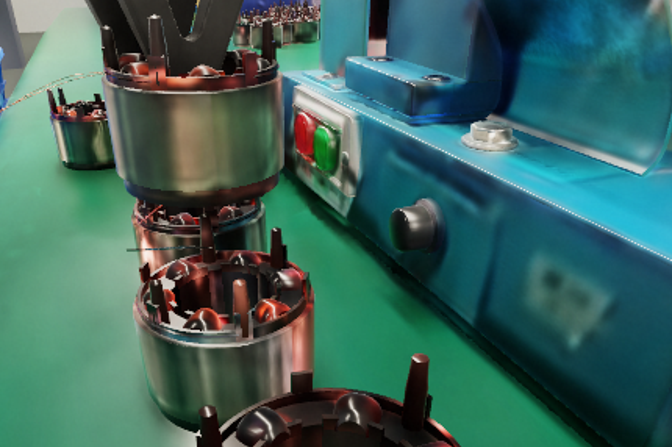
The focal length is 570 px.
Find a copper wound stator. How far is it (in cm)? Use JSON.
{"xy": [230, 157], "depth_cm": 14.7}
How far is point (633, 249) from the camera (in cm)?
12.9
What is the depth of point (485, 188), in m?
0.173
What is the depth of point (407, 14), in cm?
24.8
